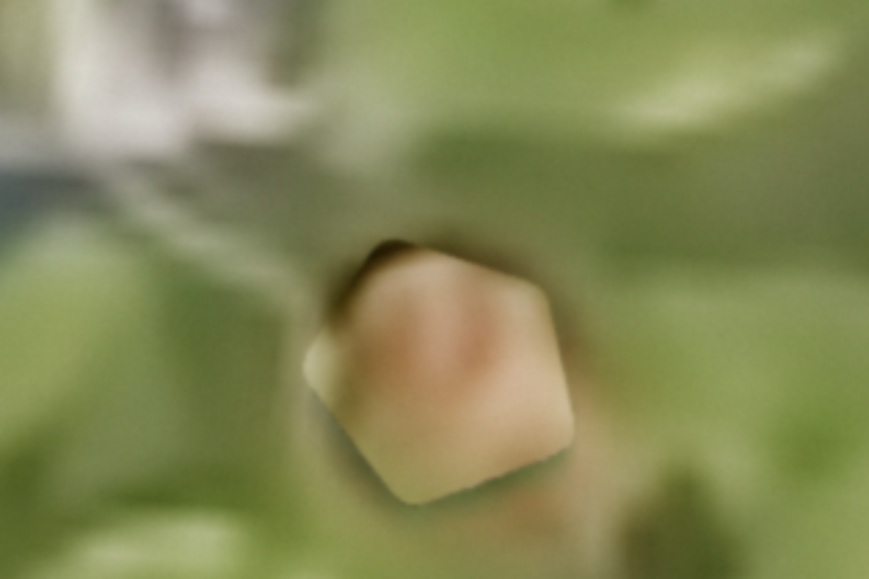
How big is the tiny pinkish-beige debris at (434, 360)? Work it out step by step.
Real size ≈ 2.1 cm
Endpoints: (388, 240), (481, 481)
Size in the image = sqrt((481 - 388)^2 + (481 - 240)^2) = 258 px
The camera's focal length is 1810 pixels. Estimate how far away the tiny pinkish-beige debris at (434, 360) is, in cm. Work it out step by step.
Distance from the camera = focal length * real size / size in the image = 1810 * 2.1 / 258 = 14.7 cm
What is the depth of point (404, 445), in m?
0.138
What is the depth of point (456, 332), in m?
0.142
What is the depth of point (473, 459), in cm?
13.8
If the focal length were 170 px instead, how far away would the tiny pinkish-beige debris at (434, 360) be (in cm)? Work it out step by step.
Distance from the camera = focal length * real size / size in the image = 170 * 2.1 / 258 = 1.4 cm
